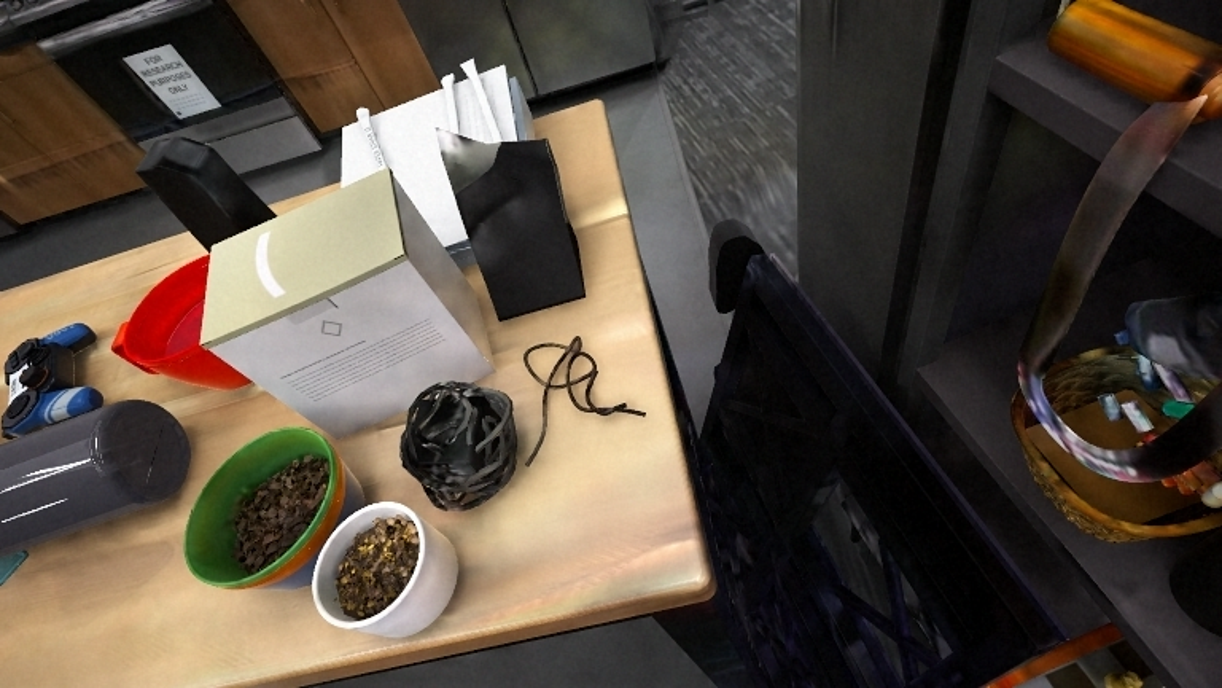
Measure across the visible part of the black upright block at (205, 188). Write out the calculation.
Actual span ≈ 7.6 cm
Edge pixels: (175, 216), (230, 166)
Span in pixels = √((230 - 175)² + (216 - 166)²) = 74 px
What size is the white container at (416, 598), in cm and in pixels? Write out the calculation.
Actual span ≈ 9.2 cm
Edge pixels: (326, 543), (446, 604)
Span in pixels = √((446 - 326)² + (604 - 543)²) = 135 px
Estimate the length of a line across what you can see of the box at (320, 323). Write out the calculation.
Actual span ≈ 18.8 cm
Edge pixels: (229, 364), (454, 263)
Span in pixels = √((454 - 229)² + (364 - 263)²) = 247 px
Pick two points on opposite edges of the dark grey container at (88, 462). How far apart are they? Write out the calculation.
Actual span ≈ 9.1 cm
Edge pixels: (67, 420), (102, 522)
Span in pixels = √((102 - 67)² + (522 - 420)²) = 108 px
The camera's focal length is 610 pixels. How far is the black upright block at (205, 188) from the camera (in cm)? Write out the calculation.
Depth = focal length × actual span / span in pixels = 610 × 7.6 / 74 = 62.6 cm
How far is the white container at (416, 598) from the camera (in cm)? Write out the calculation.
Depth = focal length × actual span / span in pixels = 610 × 9.2 / 135 = 41.6 cm
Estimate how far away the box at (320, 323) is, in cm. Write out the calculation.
Depth = focal length × actual span / span in pixels = 610 × 18.8 / 247 = 46.4 cm
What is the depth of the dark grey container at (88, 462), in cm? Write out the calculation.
Depth = focal length × actual span / span in pixels = 610 × 9.1 / 108 = 51.4 cm
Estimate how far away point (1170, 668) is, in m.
0.498
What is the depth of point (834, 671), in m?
0.838
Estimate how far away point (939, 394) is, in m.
0.687
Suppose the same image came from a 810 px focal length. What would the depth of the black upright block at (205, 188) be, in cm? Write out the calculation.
Depth = focal length × actual span / span in pixels = 810 × 7.6 / 74 = 83.2 cm
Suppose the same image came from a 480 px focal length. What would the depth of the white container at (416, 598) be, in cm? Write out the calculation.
Depth = focal length × actual span / span in pixels = 480 × 9.2 / 135 = 32.7 cm
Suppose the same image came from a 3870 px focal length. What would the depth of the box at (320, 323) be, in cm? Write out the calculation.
Depth = focal length × actual span / span in pixels = 3870 × 18.8 / 247 = 294.6 cm
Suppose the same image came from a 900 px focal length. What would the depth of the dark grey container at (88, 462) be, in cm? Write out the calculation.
Depth = focal length × actual span / span in pixels = 900 × 9.1 / 108 = 75.8 cm
